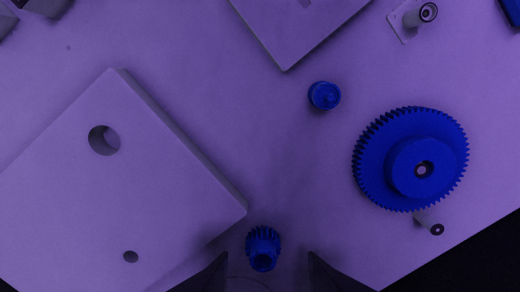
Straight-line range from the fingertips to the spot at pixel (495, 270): 17 cm.
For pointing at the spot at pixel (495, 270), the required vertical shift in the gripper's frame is down.
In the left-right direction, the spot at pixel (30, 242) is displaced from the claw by 14 cm left.
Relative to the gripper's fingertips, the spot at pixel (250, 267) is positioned 1 cm left, 1 cm down and 3 cm forward.
